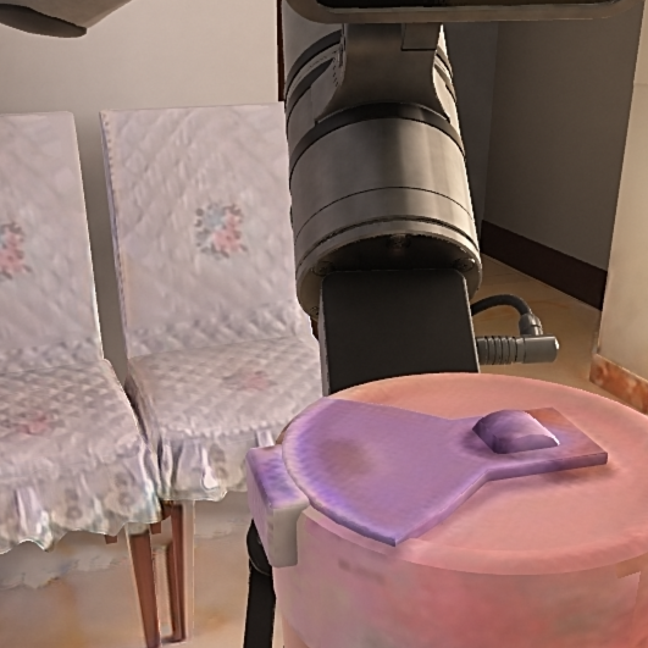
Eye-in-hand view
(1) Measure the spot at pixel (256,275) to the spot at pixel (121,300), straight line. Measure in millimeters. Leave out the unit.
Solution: 305
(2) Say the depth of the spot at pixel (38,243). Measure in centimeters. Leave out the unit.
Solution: 179.2
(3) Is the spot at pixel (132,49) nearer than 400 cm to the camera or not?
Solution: Yep
